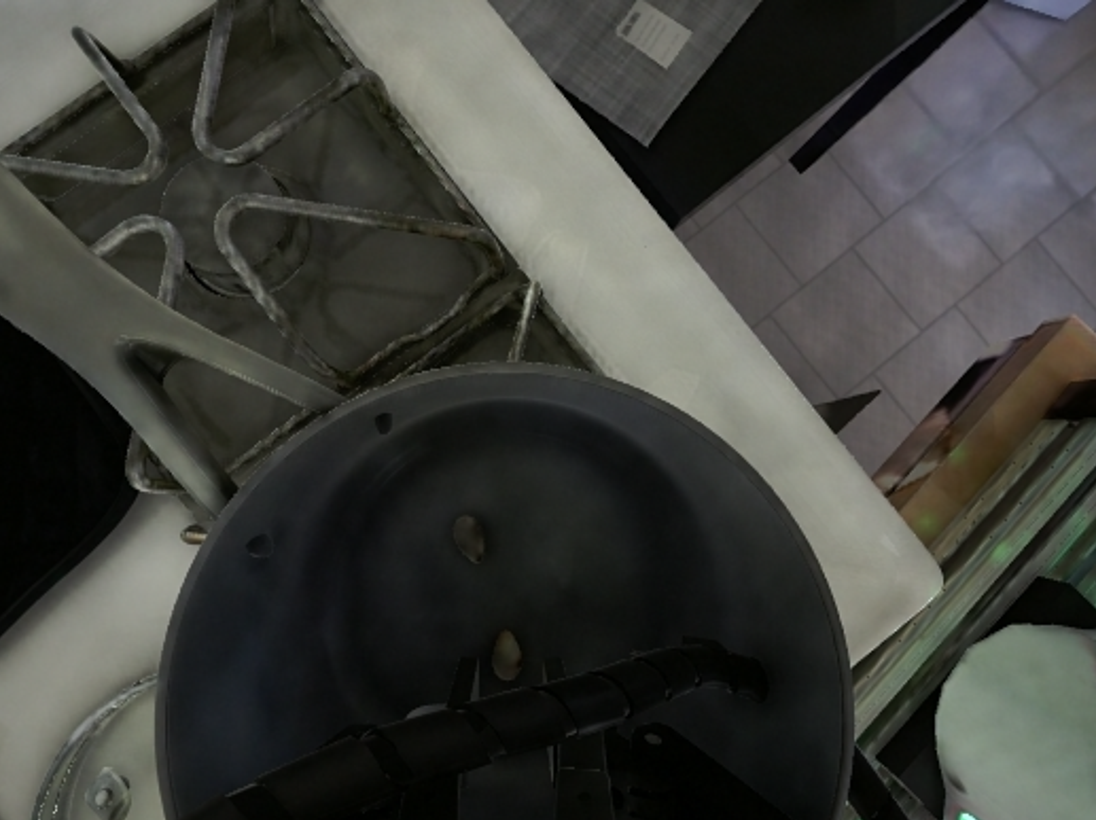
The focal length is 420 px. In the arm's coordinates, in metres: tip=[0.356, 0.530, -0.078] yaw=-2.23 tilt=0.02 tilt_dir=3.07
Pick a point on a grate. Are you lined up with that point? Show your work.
Grate: at (531, 301)
Where the gripper would land: (511, 664)
Gap right in the image: about 0.009 m
Gap up in the image: about 0.157 m
Image right, in the arm's axes = (cos(yaw), sin(yaw)) = (cos(-2.23), sin(-2.23)) = (-0.612, -0.790)
Image up, in the arm's axes = (-sin(yaw), cos(yaw)) = (0.790, -0.612)
Move = gap right * image right + gap up * image up = 0.009 * (-0.612, -0.790) + 0.157 * (0.790, -0.612) = (0.119, -0.103) m
Target = tip + move = (0.356, 0.530) + (0.119, -0.103) = (0.475, 0.427) m
Length of the move = sqrt(0.119^2 + (-0.103)^2) = 0.157 m
Lined up (within 0.02 m)? 0.157 >= 0.02, so no
